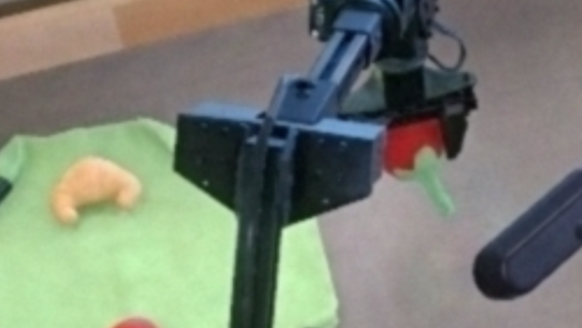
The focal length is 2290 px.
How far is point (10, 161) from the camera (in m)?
1.690
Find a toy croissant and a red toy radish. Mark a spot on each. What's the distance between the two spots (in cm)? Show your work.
Toy croissant: at (71, 194), depth: about 165.7 cm
Red toy radish: at (417, 147), depth: about 158.7 cm
Gap in the image plane: about 25.4 cm
Depth gap = 165.7 - 158.7 = 7.0 cm
Distance = sqrt(gap in the image plane^2 + depth gap^2) = sqrt(25.4^2 + 7.0^2) = 26.3 cm
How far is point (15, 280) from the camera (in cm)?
163.0
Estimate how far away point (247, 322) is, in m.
1.219
